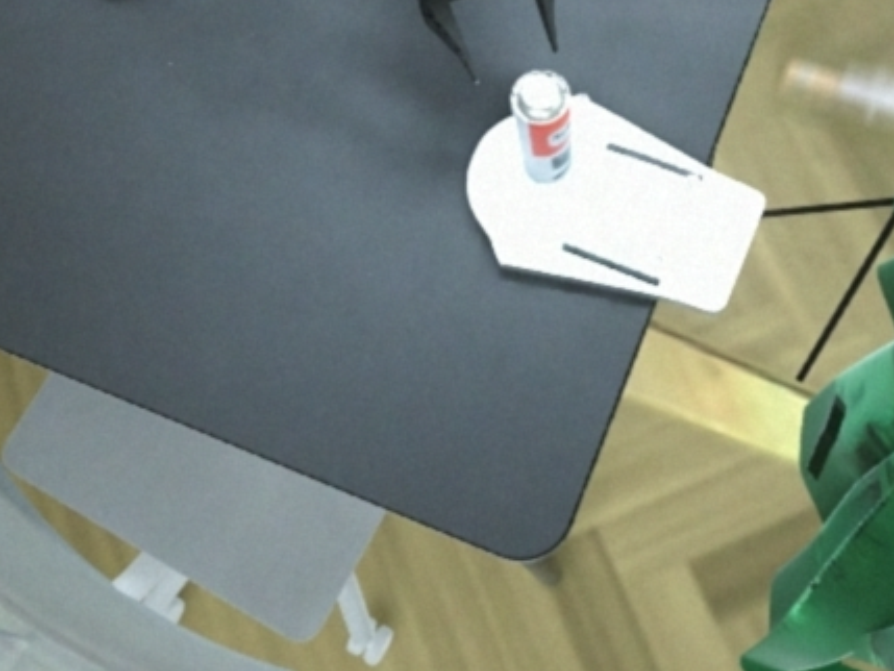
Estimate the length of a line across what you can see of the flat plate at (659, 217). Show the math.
Actual size ≈ 27.5 cm
Edges: (475, 154), (741, 259)
Size in the image = √((741 − 475)² + (259 − 154)²) = 286 px
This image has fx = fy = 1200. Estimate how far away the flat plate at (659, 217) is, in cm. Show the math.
Depth = focal length × actual size ÷ size in the image = 1200 × 27.5 ÷ 286 = 115.4 cm
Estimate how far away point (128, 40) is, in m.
1.281
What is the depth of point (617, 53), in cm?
122.4
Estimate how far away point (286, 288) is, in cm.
117.8
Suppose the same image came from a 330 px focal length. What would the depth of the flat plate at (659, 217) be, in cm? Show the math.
Depth = focal length × actual size ÷ size in the image = 330 × 27.5 ÷ 286 = 31.7 cm
